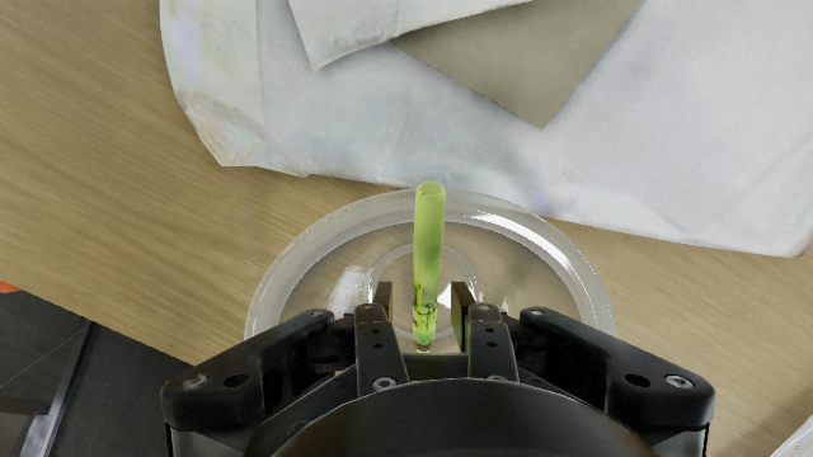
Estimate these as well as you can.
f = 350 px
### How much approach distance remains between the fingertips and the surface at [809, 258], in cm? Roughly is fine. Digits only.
5

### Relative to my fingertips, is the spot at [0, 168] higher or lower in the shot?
Higher.

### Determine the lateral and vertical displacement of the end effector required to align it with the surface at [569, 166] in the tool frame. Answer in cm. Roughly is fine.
right: 8, up: 7

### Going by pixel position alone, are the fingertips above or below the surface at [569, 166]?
Below.

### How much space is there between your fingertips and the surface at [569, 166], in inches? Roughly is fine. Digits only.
4

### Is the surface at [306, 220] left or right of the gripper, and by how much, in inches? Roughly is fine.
left: 3

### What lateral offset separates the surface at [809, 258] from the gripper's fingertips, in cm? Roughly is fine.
right: 26

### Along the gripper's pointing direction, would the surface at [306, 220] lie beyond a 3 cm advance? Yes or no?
Yes.

